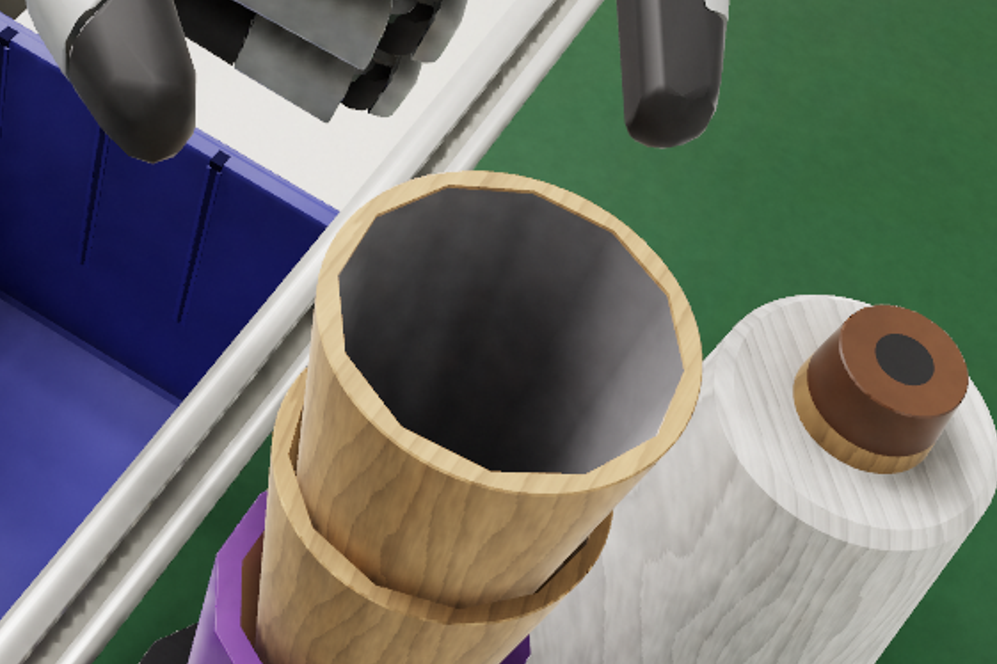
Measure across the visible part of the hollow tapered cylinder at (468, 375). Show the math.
Actual size ≈ 5.0 cm
Edge pixels: (330, 244), (611, 510)
Apparent size = √((611 − 330)² + (510 − 244)²) = 387 px
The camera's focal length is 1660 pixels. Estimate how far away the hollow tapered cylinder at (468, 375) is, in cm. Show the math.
Depth = focal length × actual size / apparent size = 1660 × 5.0 / 387 = 21.4 cm
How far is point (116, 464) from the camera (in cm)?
60.5
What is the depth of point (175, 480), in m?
0.399
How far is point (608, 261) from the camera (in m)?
0.231
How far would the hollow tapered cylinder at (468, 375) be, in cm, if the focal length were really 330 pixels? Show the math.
Depth = focal length × actual size / apparent size = 330 × 5.0 / 387 = 4.3 cm
